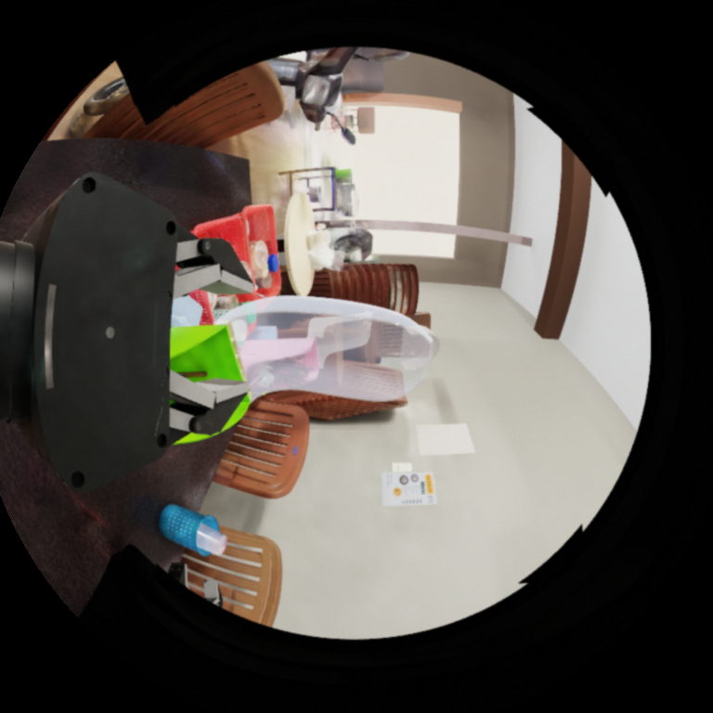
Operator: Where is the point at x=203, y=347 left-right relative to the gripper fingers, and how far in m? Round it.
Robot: 0.09 to the left
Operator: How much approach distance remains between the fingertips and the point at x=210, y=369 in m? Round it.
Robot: 0.09
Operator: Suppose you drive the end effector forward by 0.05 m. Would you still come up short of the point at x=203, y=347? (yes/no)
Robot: Yes.
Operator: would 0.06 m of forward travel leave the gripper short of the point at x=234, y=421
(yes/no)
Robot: Yes.
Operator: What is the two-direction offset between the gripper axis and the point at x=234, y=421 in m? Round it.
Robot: 0.06 to the left, 0.09 down
